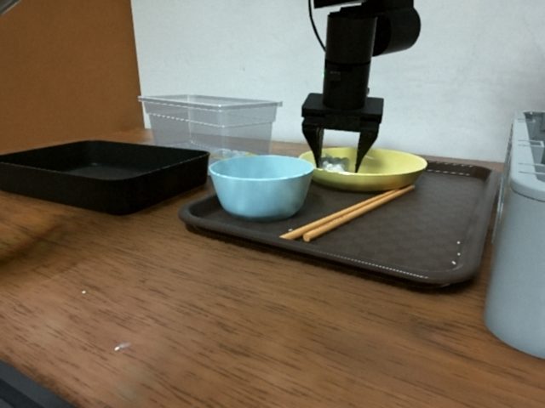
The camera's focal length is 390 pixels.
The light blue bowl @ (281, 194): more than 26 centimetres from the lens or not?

yes

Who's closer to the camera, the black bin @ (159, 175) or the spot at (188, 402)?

the spot at (188, 402)

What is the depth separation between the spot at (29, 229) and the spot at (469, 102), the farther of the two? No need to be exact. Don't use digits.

twenty-nine centimetres

